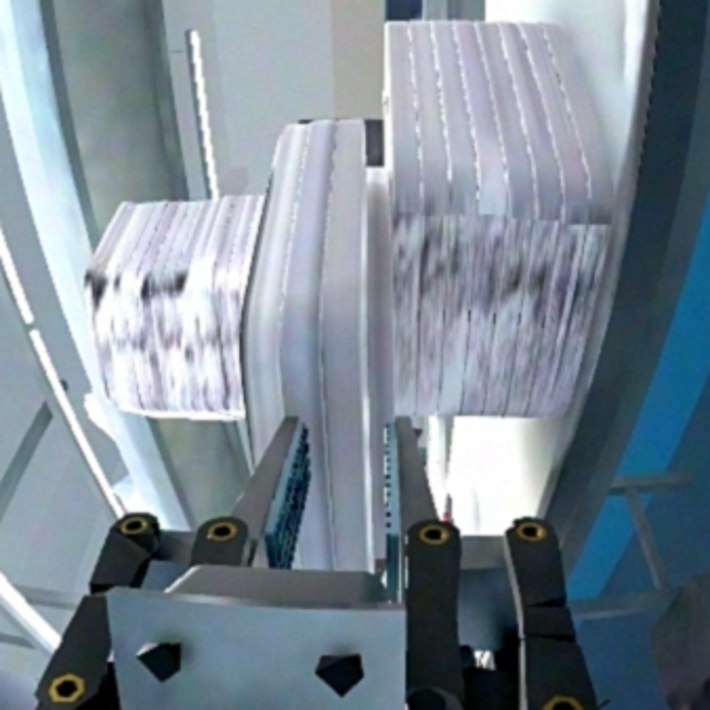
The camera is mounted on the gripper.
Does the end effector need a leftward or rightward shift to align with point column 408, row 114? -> Pretty sure it's right.
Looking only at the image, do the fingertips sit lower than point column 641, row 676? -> No.
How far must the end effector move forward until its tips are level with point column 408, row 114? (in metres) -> Roughly 0.125 m.
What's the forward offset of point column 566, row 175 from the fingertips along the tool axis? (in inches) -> Around 3.8 in forward.
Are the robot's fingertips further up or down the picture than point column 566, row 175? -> In the picture, the robot's fingertips appear further down.
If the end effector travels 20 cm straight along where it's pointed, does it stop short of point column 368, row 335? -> no
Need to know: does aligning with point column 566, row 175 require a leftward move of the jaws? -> no
